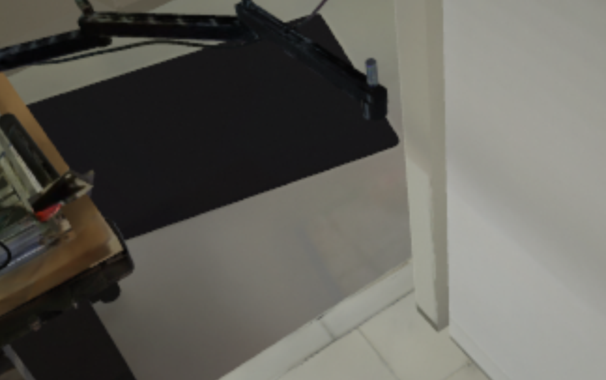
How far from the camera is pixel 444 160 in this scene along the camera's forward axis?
0.894ft

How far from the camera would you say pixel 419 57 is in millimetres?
240

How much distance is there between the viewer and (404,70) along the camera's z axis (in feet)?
0.828

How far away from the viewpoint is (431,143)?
262 mm

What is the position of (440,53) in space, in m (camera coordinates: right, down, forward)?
(0.042, -0.041, 0.238)

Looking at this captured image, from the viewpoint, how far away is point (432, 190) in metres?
0.280

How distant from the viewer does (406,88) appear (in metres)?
0.258

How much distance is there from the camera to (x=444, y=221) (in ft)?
0.972

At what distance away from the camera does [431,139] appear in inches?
10.28

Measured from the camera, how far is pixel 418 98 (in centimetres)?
25.4
